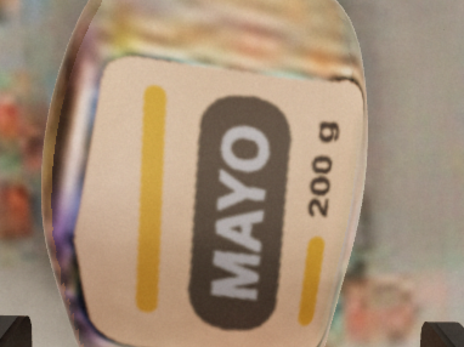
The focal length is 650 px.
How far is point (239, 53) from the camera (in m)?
0.145
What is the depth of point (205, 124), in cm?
14.7
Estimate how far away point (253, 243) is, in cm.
15.0
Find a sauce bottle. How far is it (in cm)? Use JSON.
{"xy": [174, 301], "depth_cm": 15.1}
